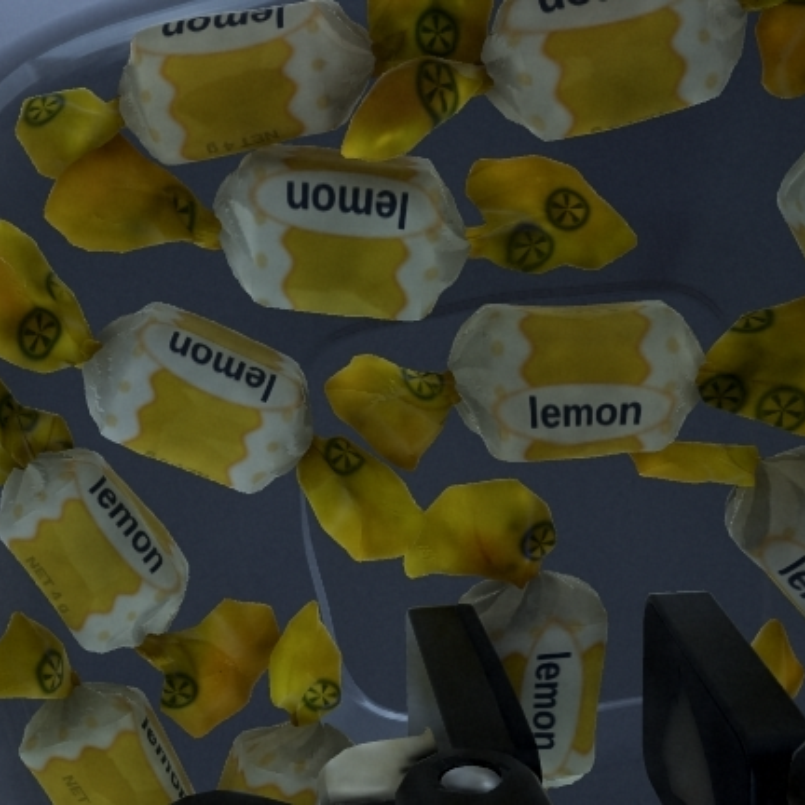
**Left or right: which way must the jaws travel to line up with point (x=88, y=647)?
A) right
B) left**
B) left

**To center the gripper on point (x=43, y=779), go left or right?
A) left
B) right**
A) left

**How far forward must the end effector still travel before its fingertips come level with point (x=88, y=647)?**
0.006 m

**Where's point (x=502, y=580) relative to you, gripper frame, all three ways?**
Left: 0.005 m, up: 0.009 m, forward: 0.006 m

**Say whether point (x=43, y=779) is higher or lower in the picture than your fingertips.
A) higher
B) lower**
B) lower

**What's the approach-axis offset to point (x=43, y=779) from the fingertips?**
0.006 m

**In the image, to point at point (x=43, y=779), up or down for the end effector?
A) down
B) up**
A) down

